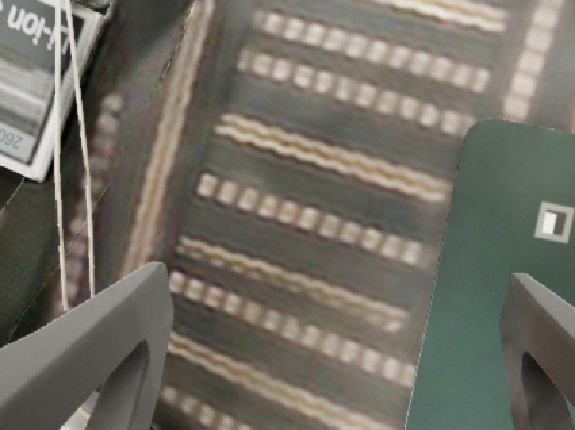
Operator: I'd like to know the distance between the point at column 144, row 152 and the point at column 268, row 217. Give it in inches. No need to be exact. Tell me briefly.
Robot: Around 2 in.
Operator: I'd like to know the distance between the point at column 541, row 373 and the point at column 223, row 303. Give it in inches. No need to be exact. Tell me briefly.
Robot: Around 5 in.
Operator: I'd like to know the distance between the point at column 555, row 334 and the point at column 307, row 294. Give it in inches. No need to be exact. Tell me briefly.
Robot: Around 4 in.
